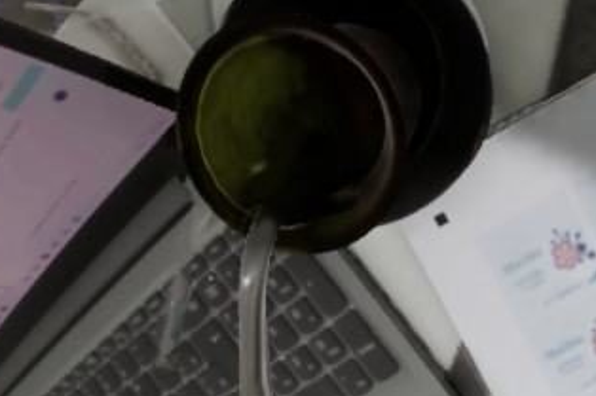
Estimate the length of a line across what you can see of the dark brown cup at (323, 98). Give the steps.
Actual size ≈ 10.4 cm
Endpoints: (186, 167), (475, 22)
Size in pixels = √((475 − 186)² + (167 − 22)²) = 323 px
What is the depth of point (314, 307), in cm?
25.9
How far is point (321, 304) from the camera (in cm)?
25.7
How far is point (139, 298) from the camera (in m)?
0.297
